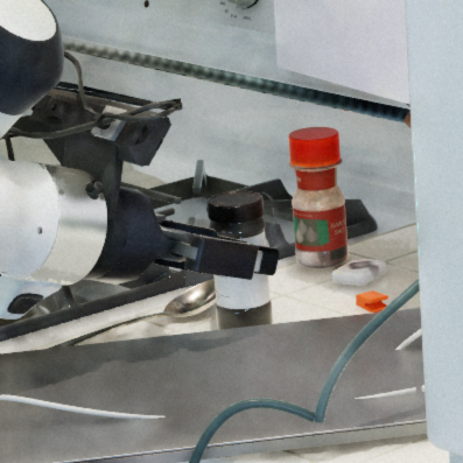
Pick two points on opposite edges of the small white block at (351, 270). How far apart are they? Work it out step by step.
Physical span ≈ 4.2 cm
Edge pixels: (334, 269), (383, 273)
Span in pixels = √((383 − 334)² + (273 − 269)²) = 49 px
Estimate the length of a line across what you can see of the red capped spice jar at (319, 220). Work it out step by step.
Physical span ≈ 8.9 cm
Edge pixels: (315, 166), (323, 268)
Span in pixels = √((323 − 315)² + (268 − 166)²) = 102 px
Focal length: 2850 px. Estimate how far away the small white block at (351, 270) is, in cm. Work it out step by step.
Depth = focal length × physical span ÷ span in pixels = 2850 × 4.2 ÷ 49 = 244.3 cm
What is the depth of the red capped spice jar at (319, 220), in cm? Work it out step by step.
Depth = focal length × physical span ÷ span in pixels = 2850 × 8.9 ÷ 102 = 248.7 cm
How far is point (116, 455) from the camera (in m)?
1.987
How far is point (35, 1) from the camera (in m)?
2.065
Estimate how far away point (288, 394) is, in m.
2.079
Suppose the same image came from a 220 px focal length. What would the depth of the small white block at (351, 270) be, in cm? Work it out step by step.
Depth = focal length × physical span ÷ span in pixels = 220 × 4.2 ÷ 49 = 18.9 cm
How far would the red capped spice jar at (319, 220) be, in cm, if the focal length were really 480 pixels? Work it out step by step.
Depth = focal length × physical span ÷ span in pixels = 480 × 8.9 ÷ 102 = 41.9 cm
